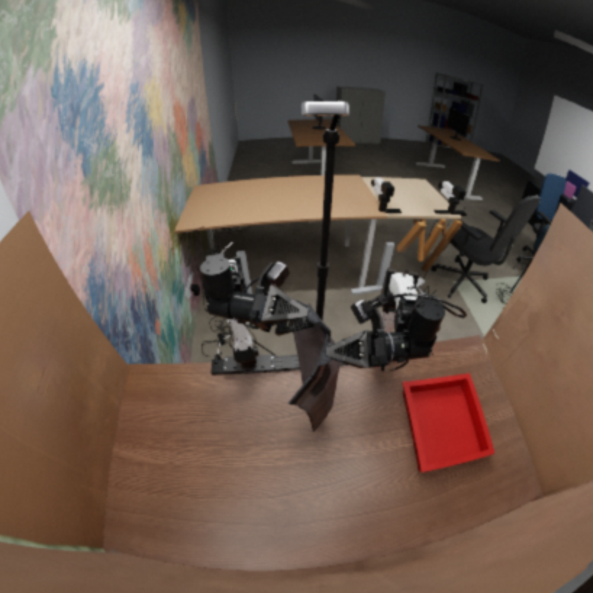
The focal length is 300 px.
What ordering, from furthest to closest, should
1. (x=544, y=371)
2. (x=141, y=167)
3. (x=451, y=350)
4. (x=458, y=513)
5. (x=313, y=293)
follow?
(x=313, y=293)
(x=141, y=167)
(x=451, y=350)
(x=544, y=371)
(x=458, y=513)

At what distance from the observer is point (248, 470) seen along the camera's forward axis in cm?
85.4

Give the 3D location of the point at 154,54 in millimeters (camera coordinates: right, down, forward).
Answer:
(-893, -1518, 1255)

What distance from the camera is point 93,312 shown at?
91.7cm

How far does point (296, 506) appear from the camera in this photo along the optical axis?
76.7 cm

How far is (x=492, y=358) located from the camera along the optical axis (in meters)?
1.097

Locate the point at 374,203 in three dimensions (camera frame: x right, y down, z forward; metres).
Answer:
(0.588, -0.697, 2.090)

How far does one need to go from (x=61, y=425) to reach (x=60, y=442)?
2.15 inches

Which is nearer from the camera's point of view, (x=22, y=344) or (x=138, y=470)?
(x=22, y=344)

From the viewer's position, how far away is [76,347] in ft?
2.530

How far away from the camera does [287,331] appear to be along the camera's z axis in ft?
1.935

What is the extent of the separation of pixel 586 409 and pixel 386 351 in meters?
0.804

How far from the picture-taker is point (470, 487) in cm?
75.0

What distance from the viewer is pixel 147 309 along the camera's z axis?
1404mm

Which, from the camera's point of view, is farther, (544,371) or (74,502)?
(544,371)

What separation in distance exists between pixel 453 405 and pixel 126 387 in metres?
1.319

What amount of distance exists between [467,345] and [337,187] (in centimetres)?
162.8
